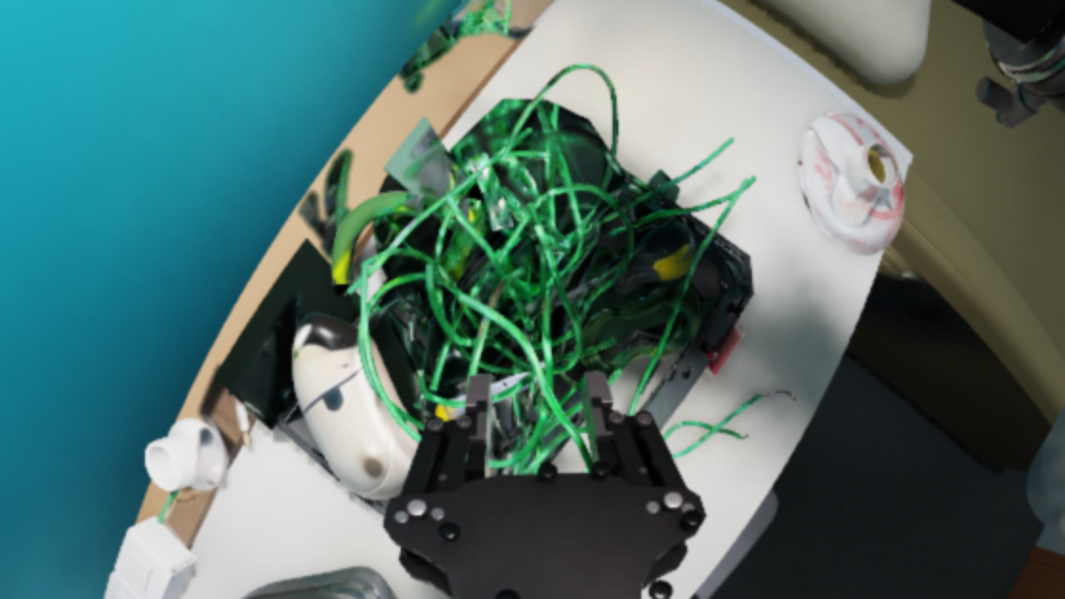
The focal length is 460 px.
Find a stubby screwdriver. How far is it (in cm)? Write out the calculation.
Location: (644, 268)
Edge pixels: (622, 275), (696, 238)
Size in pixels = √((696 − 622)² + (275 − 238)²) = 83 px
True size ≈ 5.2 cm
Distance from the camera = focal length × true size ÷ size in pixels = 460 × 5.2 ÷ 83 = 28.8 cm
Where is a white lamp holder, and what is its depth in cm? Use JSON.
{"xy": [859, 161], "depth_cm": 32.0}
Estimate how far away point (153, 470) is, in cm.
23.4
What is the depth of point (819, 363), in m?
0.327
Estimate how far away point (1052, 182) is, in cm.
49.5
